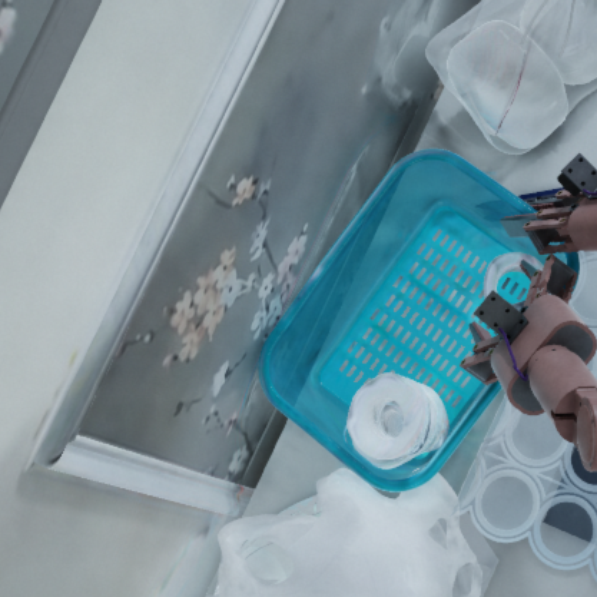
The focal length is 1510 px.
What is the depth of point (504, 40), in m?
1.437
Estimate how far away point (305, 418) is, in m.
1.443
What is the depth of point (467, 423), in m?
1.404
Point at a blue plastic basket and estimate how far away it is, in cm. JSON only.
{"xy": [319, 397], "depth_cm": 150.3}
